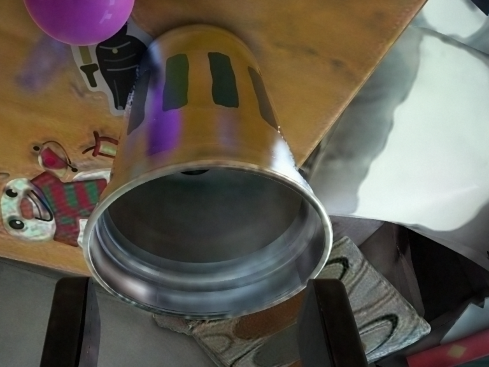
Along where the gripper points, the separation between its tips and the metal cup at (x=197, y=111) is 9.7 cm.
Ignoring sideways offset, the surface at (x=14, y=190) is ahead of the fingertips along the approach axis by 18.4 cm.
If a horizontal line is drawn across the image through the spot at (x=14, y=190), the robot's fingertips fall below it.
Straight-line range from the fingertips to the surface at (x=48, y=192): 25.3 cm.
